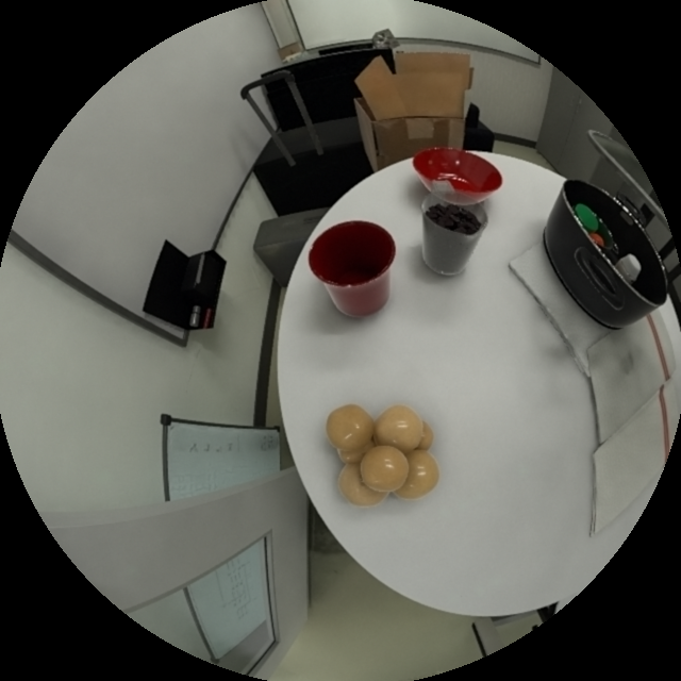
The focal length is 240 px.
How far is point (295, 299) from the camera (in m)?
0.329
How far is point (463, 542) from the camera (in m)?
0.178
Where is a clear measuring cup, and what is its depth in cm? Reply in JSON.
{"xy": [439, 255], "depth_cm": 26.1}
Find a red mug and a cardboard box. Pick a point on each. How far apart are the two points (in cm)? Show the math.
Red mug: pixel (343, 260), depth ~ 29.7 cm
Cardboard box: pixel (424, 90), depth ~ 35.6 cm
Gap in the image plane ~ 59.5 cm
Depth gap = 35.6 - 29.7 = 5.9 cm
Total distance = sqrt(gap in the image plane**2 + depth gap**2) = sqrt(59.5**2 + 5.9**2) = 59.8 cm
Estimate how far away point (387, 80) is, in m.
0.336
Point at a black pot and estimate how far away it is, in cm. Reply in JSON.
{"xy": [570, 246], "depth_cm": 19.4}
